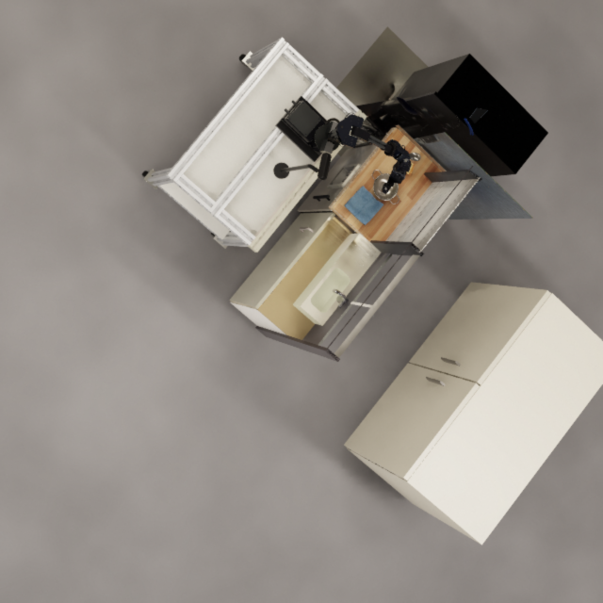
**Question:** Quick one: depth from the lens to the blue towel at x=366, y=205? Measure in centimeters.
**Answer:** 421

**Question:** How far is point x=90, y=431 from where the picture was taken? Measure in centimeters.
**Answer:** 449

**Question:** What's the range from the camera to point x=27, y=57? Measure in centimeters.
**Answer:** 434

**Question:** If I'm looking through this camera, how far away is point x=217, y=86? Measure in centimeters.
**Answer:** 455

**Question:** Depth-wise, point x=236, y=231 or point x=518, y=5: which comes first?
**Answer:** point x=236, y=231

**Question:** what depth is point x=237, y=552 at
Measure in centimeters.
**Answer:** 469

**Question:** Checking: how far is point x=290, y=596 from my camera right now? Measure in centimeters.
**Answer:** 477

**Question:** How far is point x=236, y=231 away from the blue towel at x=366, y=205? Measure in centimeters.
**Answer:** 49

